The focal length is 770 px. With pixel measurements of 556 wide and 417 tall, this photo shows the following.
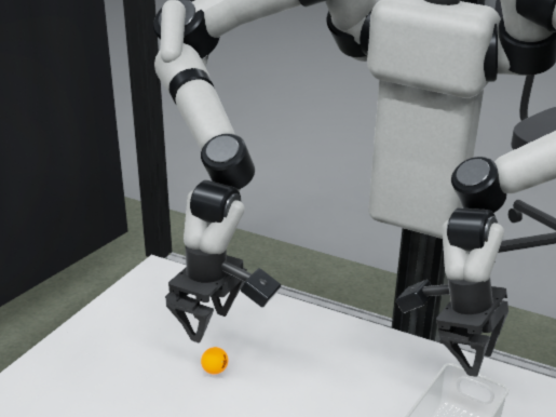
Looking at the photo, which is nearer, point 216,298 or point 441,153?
point 216,298

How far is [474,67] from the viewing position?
1.165m

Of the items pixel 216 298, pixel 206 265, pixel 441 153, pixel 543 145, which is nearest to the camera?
pixel 543 145

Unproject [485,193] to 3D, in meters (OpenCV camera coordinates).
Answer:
(0.269, -0.019, 0.979)

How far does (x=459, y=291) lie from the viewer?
0.989m

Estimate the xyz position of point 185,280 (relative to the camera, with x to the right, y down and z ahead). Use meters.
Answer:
(-0.129, 0.101, 1.106)

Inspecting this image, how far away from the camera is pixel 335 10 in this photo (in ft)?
4.099

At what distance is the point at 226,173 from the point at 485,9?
48.8cm

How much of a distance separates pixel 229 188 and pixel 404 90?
1.226 feet

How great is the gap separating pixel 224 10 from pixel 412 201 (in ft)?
1.488

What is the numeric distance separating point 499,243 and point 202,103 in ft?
1.543

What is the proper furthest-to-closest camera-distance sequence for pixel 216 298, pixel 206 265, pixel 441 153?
pixel 441 153 → pixel 216 298 → pixel 206 265

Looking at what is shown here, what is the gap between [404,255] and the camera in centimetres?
155.0

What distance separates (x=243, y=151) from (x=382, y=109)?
333mm

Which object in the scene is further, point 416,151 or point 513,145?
point 513,145

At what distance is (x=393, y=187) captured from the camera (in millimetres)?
1358

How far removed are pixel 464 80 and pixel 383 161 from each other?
0.752 feet

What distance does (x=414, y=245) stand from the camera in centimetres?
154.6

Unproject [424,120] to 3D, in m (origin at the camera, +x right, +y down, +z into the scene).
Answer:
(0.245, -0.148, 1.272)

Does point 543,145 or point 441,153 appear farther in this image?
point 441,153

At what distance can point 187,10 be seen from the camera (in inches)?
48.61

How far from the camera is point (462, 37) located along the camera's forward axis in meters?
1.150

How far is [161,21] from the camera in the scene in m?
1.245
